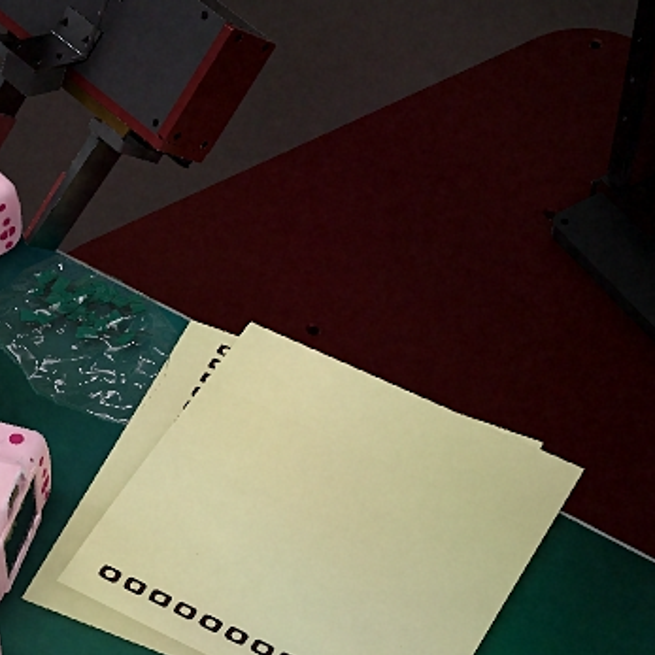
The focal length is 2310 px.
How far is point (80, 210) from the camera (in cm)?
122.5
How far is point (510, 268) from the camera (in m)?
1.816
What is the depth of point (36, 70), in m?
1.170
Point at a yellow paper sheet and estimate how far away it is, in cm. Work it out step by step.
Pixel: (310, 470)
Endpoints: (155, 445), (498, 612)
Apparent size = √((498 − 155)² + (612 − 445)²) = 381 px
True size ≈ 19.2 cm
Distance = focal length × true size ÷ apparent size = 2310 × 19.2 ÷ 381 = 116.4 cm
